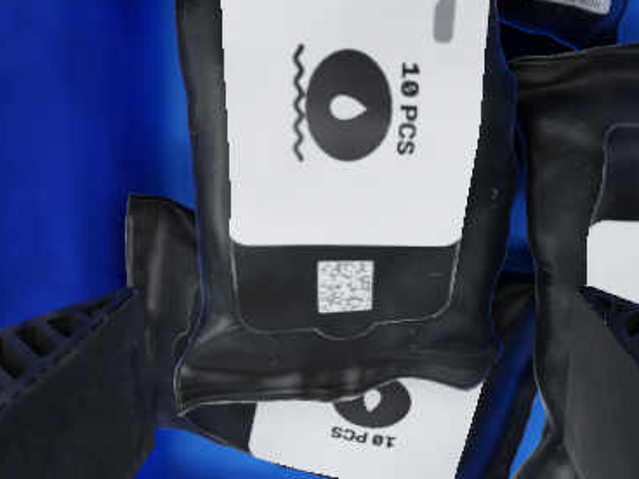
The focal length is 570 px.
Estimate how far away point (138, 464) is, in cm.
8.2
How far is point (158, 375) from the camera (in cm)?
17.3
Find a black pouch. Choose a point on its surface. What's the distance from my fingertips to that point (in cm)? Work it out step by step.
Where the fingertips would meet: at (361, 344), depth ≈ 9.3 cm
Black pouch: at (368, 160), depth ≈ 12.3 cm
Forward = object depth - fingertip depth = 12.3 - 9.3 = 3.0 cm
Right of the fingertips ≈ 0.0 cm
Down from the fingertips ≈ -3.1 cm
Straight-line distance = √(forward² + right² + down²) = √(3.0² + 0.0² + (-3.1)²) = 4.3 cm
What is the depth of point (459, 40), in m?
0.12
